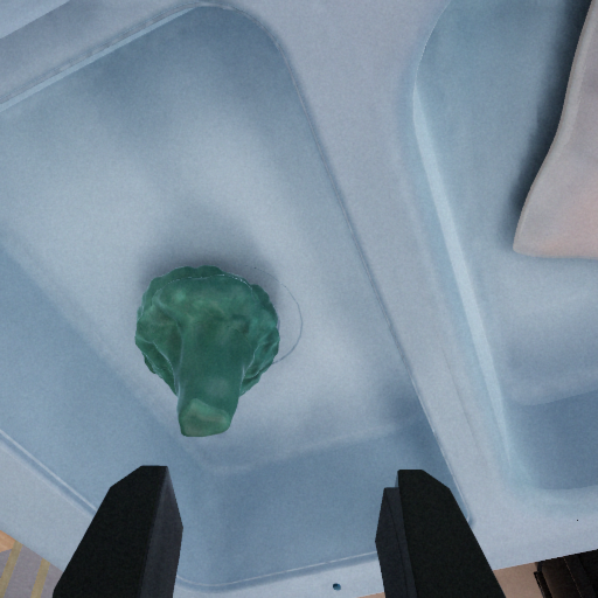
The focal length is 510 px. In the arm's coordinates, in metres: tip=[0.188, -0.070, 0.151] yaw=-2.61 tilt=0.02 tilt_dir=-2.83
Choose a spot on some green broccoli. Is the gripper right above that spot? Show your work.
Green broccoli: pixel (231, 345)
Spot straight below the gripper: (286, 299)
Gap right in the picture ~ -0.017 m
Gap up in the picture ~ 0.005 m (measured in the arm's xy plane; from this camera angle, the point appears below the landing spot)
Picture right, in the arm's axes = (cos(yaw), sin(yaw)) = (cos(-2.61), sin(-2.61)) = (-0.862, -0.507)
Picture up, in the arm's axes = (-sin(yaw), cos(yaw)) = (0.507, -0.862)
Move = gap right * picture right + gap up * picture up = -0.017 * (-0.862, -0.507) + 0.005 * (0.507, -0.862) = (0.017, 0.004) m
Target = tip + move = (0.188, -0.070) + (0.017, 0.004) = (0.205, -0.066) m
Distance to move = sqrt(0.017**2 + 0.004**2) = 0.017 m
Lined up (within 0.02 m)? 0.017 < 0.02, so yes
